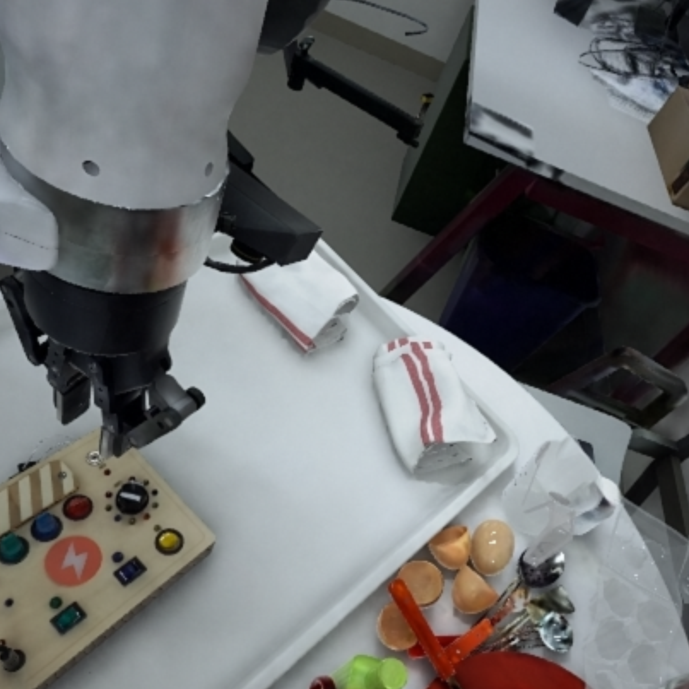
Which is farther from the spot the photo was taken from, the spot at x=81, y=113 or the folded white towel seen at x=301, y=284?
the folded white towel seen at x=301, y=284
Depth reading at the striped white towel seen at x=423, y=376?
~71 centimetres
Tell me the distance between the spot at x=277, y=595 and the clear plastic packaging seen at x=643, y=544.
~43 centimetres
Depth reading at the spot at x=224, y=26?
~20 centimetres
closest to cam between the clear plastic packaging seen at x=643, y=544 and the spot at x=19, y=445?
the spot at x=19, y=445
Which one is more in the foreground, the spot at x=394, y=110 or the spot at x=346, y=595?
the spot at x=346, y=595
